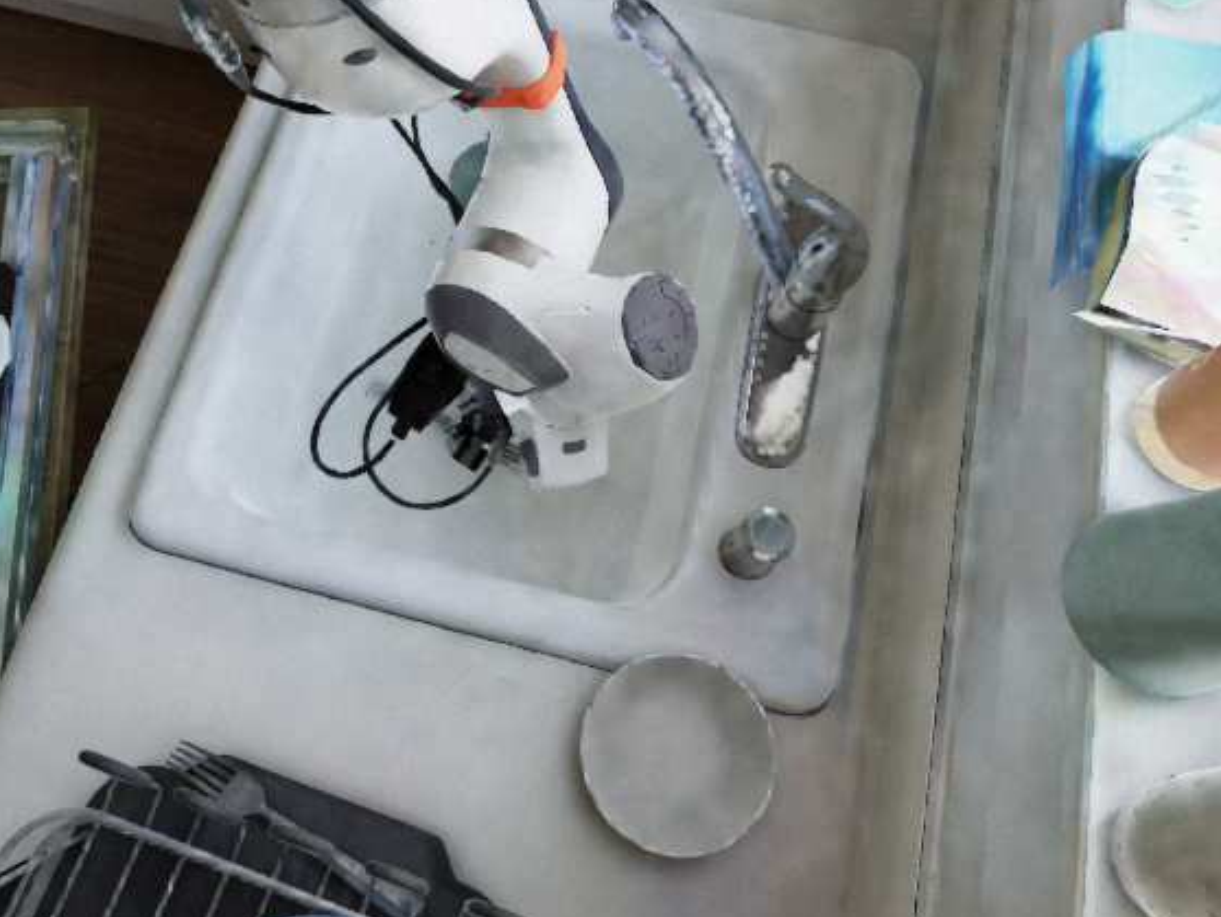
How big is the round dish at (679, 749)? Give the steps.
Actual size ≈ 13.6 cm
Edge pixels: (606, 682), (750, 827)
Size in pixels = sqrt((750 - 606)^2 + (827 - 682)^2) = 204 px
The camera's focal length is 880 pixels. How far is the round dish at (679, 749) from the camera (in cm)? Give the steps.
Distance = focal length * actual size / size in pixels = 880 * 13.6 / 204 = 58.7 cm
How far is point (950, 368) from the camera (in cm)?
67.7
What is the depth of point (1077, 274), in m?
0.519
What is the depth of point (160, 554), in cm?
67.7
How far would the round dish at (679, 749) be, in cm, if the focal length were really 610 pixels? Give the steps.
Distance = focal length * actual size / size in pixels = 610 * 13.6 / 204 = 40.7 cm
